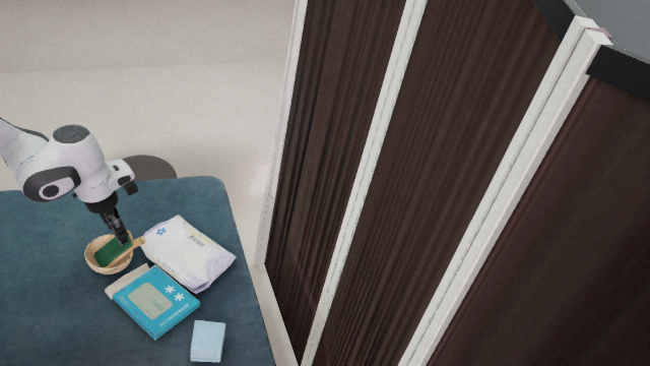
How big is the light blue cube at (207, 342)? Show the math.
True size ≈ 9.1 cm
Opposite edges: (205, 361), (210, 321)
Size in the image = √((210 − 205)² + (361 − 321)²) = 40 px
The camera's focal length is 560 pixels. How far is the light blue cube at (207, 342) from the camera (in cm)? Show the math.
Depth = focal length × true size ÷ size in the image = 560 × 9.1 ÷ 40 = 127.4 cm
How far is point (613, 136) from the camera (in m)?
0.534
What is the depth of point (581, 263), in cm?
62.3
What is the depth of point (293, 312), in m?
2.090
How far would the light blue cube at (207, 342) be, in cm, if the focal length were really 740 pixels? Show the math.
Depth = focal length × true size ÷ size in the image = 740 × 9.1 ÷ 40 = 168.3 cm
